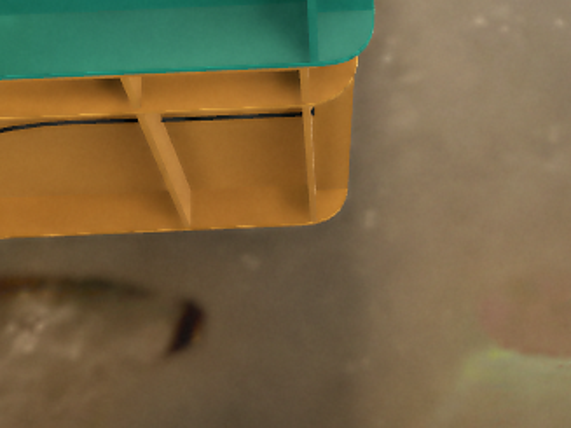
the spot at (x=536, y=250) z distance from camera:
529 millimetres.
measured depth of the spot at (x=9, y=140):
465 millimetres.
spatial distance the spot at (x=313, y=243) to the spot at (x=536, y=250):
100 millimetres.
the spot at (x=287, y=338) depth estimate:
521 millimetres.
